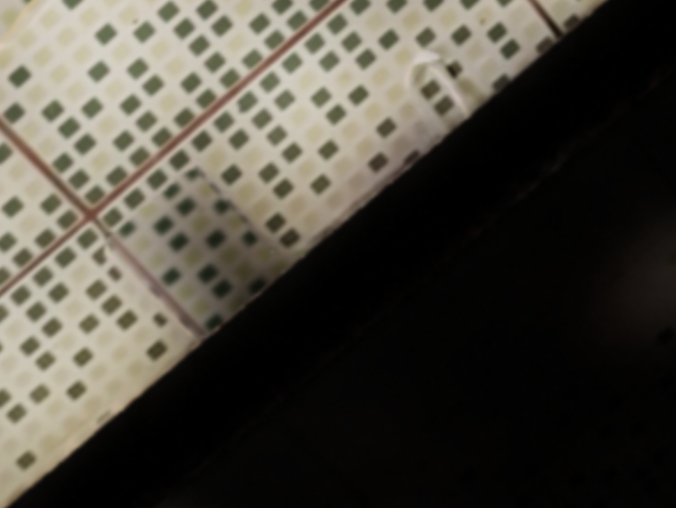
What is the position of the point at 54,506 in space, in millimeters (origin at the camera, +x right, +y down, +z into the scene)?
(-194, 173, 2400)

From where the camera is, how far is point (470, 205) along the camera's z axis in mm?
2412

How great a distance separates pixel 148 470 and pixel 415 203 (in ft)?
0.85

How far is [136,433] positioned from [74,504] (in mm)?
66

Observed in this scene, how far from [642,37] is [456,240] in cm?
18.7

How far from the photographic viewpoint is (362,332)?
2.43 m

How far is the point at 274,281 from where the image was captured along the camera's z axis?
93.60 inches

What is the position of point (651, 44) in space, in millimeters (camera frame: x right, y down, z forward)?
(214, -142, 2404)

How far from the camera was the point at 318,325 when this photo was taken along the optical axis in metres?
2.41

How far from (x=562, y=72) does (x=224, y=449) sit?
1.145 ft

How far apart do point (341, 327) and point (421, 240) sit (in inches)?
3.23

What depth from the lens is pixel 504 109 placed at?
2381 millimetres

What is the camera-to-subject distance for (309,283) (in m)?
2.39

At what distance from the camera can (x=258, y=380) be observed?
2416mm

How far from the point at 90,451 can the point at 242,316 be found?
0.455 ft

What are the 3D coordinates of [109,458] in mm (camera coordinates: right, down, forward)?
(-156, 139, 2398)

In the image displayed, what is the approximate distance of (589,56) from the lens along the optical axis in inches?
94.00

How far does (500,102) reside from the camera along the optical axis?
2377mm
